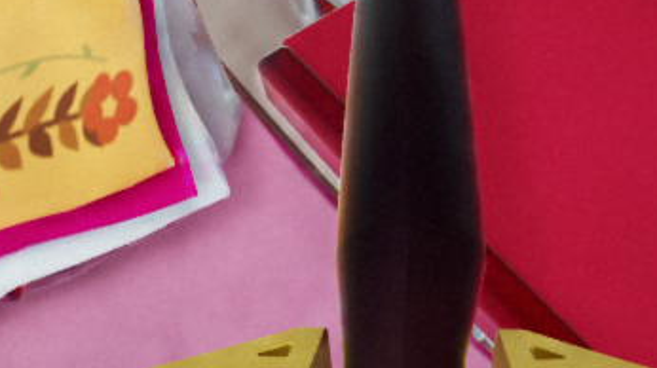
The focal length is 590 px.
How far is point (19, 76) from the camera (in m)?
0.244
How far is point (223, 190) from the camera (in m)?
0.283
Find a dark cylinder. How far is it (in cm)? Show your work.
Pixel: (411, 128)
Edges: (340, 185), (480, 185)
Size in pixels = 480 - 340 = 140 px
Actual size ~ 2.3 cm
Distance from the camera = focal length * actual size / size in pixels = 590 * 2.3 / 140 = 9.7 cm
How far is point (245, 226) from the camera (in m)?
0.304
